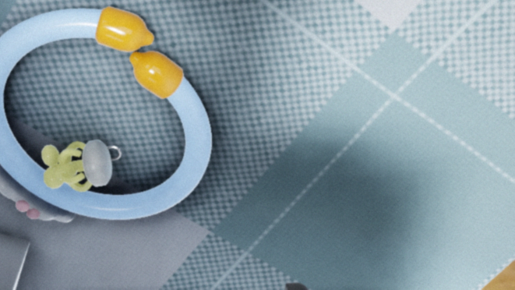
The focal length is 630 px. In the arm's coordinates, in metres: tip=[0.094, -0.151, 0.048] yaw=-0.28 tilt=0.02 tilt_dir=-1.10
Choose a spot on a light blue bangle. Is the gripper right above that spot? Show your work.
Light blue bangle: at (51, 26)
Going straight down, the gripper lands at: (208, 154)
Offset right in the image ≈ -0.034 m
Offset up in the image ≈ 0.035 m
Image right, in the arm's axes = (cos(yaw), sin(yaw)) = (cos(-0.28), sin(-0.28)) = (0.961, -0.276)
Image up, in the arm's axes = (-sin(yaw), cos(yaw)) = (0.276, 0.961)
Move = offset right × image right + offset up × image up = -0.034 × (0.961, -0.276) + 0.035 × (0.276, 0.961) = (-0.023, 0.043) m
New position = tip + move = (0.094, -0.151) + (-0.023, 0.043) = (0.071, -0.108) m
Distance to move = √((-0.023)² + 0.043²) = 0.049 m
Lined up (within 0.02 m)? 0.049 ≥ 0.02, so no
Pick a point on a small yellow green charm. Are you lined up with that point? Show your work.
Small yellow green charm: at (97, 153)
Going straight down, the gripper lands at: (208, 154)
Offset right in the image ≈ -0.028 m
Offset up in the image ≈ 0.002 m
Image right, in the arm's axes = (cos(yaw), sin(yaw)) = (cos(-0.28), sin(-0.28)) = (0.961, -0.276)
Image up, in the arm's axes = (-sin(yaw), cos(yaw)) = (0.276, 0.961)
Move = offset right × image right + offset up × image up = -0.028 × (0.961, -0.276) + 0.002 × (0.276, 0.961) = (-0.026, 0.010) m
New position = tip + move = (0.094, -0.151) + (-0.026, 0.010) = (0.068, -0.141) m
Distance to move = √((-0.026)² + 0.010²) = 0.028 m
Lined up (within 0.02 m)? 0.028 ≥ 0.02, so no
